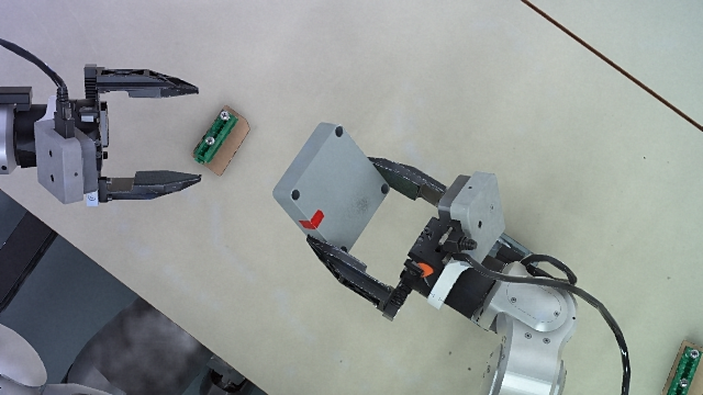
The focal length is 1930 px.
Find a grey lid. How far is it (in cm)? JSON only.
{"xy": [339, 175], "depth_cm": 147.2}
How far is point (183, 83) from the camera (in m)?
1.493
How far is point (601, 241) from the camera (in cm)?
162.1
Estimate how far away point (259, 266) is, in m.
1.653
